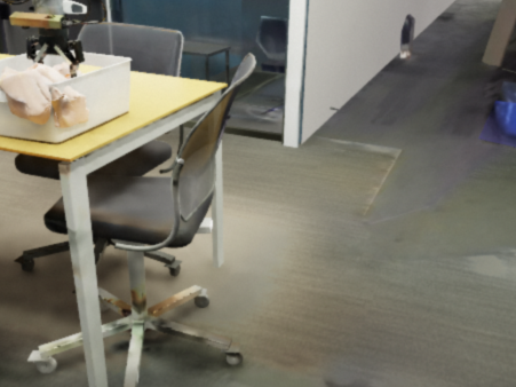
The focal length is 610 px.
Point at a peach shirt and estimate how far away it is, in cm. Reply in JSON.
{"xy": [22, 96], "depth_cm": 146.3}
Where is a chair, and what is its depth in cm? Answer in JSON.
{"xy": [119, 213], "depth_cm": 174.8}
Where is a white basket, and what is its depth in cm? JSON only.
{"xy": [103, 99], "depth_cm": 168.8}
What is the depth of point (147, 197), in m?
1.855
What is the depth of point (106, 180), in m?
1.953
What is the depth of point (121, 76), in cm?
175.7
